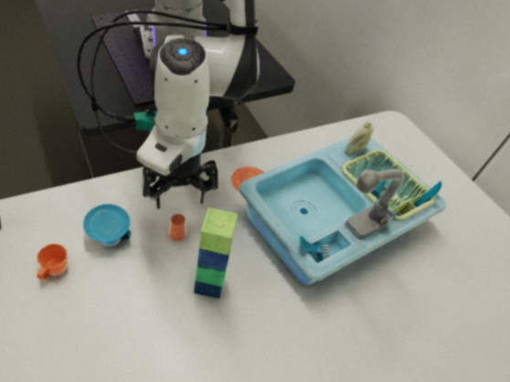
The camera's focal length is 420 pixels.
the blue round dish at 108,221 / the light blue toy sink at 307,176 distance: 48.8 centimeters
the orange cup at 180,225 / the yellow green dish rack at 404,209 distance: 50.0 centimeters
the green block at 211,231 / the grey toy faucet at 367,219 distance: 36.5 centimeters
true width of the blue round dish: 9.7 centimeters
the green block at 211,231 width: 5.3 centimeters
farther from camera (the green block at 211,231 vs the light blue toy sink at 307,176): the light blue toy sink
